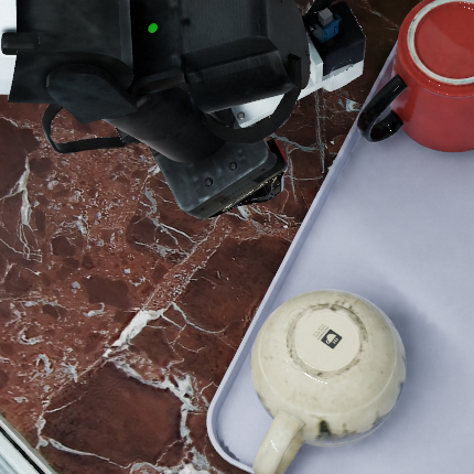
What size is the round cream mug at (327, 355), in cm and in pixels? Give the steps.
Actual size: about 10.6 cm
Opposite edges: (326, 288), (330, 447)
Apparent size = sqrt((330 - 326)^2 + (447 - 288)^2) = 159 px
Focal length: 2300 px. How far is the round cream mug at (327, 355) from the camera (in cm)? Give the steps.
Depth = focal length * actual size / apparent size = 2300 * 10.6 / 159 = 153.3 cm
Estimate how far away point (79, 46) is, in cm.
123.3
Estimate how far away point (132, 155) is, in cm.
167.6
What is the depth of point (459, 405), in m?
1.572
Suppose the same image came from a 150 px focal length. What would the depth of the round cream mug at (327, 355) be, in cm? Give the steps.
Depth = focal length * actual size / apparent size = 150 * 10.6 / 159 = 10.0 cm
